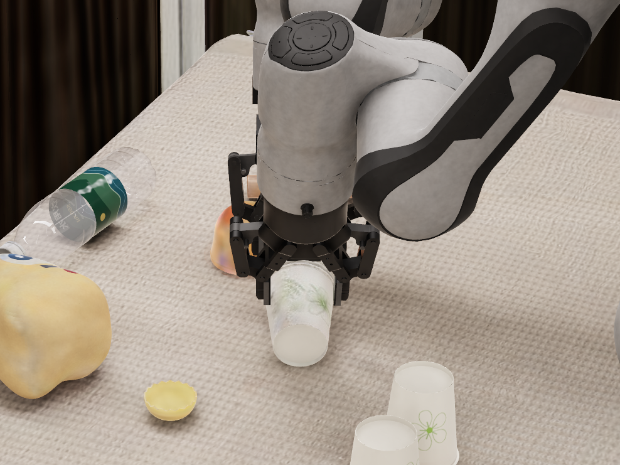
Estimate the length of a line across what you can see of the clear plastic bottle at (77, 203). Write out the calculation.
Actual size: about 6.0 cm
Edge pixels: (64, 185), (98, 232)
Size in the image = sqrt((98 - 64)^2 + (232 - 185)^2) = 58 px
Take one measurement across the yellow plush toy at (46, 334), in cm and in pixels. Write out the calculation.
Actual size: about 13.8 cm
Edge pixels: (9, 253), (68, 380)
Size in the image = sqrt((68 - 9)^2 + (380 - 253)^2) = 140 px
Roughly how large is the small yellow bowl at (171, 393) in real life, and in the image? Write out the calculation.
Actual size: about 4.7 cm
Edge pixels: (144, 400), (196, 400)
Size in the image = 196 - 144 = 52 px
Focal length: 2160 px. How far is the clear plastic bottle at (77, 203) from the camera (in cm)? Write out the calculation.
Depth = focal length * actual size / size in the image = 2160 * 6.0 / 58 = 223.4 cm
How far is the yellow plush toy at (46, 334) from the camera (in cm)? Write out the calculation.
Depth = focal length * actual size / size in the image = 2160 * 13.8 / 140 = 212.9 cm
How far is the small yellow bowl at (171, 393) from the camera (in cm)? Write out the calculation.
Depth = focal length * actual size / size in the image = 2160 * 4.7 / 52 = 195.2 cm
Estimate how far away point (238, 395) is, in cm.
199.9
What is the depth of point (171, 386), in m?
1.984
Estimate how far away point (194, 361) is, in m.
2.051
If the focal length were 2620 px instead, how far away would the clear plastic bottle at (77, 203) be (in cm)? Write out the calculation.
Depth = focal length * actual size / size in the image = 2620 * 6.0 / 58 = 271.0 cm
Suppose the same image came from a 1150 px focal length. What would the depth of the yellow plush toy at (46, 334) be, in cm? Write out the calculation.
Depth = focal length * actual size / size in the image = 1150 * 13.8 / 140 = 113.4 cm
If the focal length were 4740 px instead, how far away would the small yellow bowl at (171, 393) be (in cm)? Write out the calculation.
Depth = focal length * actual size / size in the image = 4740 * 4.7 / 52 = 428.4 cm
